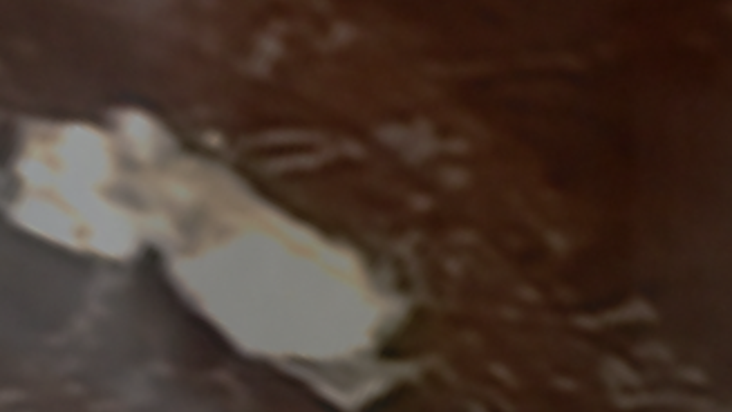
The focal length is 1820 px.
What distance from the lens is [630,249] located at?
5.21 inches

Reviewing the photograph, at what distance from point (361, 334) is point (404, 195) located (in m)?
0.012

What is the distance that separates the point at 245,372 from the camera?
0.138 meters

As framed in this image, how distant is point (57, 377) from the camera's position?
5.49 inches

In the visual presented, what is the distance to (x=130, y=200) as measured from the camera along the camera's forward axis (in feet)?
0.437

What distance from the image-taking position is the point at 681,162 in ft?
0.425

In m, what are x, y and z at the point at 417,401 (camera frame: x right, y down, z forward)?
(0.004, 0.015, 0.138)

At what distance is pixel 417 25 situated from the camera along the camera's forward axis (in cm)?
12.7

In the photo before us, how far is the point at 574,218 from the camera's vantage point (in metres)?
0.132

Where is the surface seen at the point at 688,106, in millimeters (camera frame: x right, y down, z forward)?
(23, -7, 128)

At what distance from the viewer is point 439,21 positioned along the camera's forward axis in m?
0.126

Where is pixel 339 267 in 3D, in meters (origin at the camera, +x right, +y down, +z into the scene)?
(-0.002, 0.004, 0.134)

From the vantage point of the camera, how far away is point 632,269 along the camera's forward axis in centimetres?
13.3
